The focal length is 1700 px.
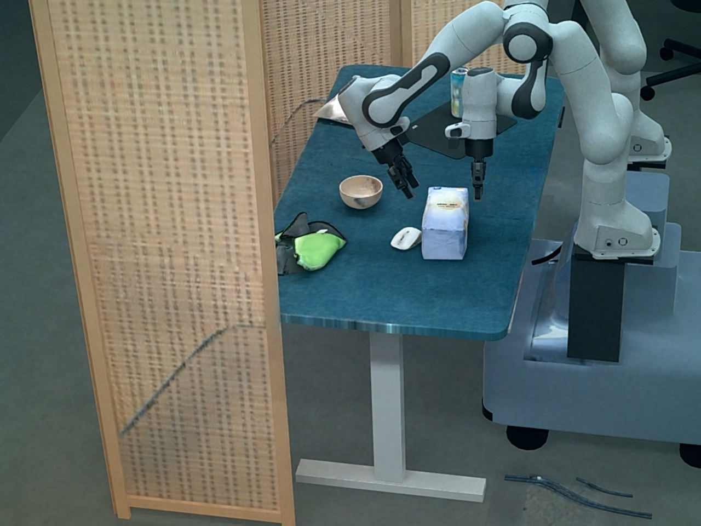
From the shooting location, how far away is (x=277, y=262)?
445.3 centimetres

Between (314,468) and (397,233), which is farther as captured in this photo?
(314,468)

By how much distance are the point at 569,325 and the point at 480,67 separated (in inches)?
29.04

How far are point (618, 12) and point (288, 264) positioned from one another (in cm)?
112.7

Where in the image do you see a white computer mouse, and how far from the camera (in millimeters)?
(404, 239), 4488 millimeters

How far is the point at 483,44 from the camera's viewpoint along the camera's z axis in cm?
420.3

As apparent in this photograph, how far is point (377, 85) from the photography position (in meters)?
4.310

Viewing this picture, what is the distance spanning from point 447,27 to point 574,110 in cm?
37.7

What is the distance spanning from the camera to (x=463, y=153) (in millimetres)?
4906

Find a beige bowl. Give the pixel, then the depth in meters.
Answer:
[365, 187], 4.718 meters

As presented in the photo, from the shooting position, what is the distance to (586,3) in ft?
15.099

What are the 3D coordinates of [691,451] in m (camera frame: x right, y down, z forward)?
(0.960, 0.530, 4.785)

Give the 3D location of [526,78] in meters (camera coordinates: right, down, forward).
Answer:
(0.451, -0.475, 4.371)

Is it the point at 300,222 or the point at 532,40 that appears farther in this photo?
the point at 300,222

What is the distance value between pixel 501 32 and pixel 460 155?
2.438 ft

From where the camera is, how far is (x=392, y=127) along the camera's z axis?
437.3 centimetres

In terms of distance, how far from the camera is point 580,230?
444.2cm

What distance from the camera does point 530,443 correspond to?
4.889 metres

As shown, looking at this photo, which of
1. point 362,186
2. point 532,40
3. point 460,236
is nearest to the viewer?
point 532,40
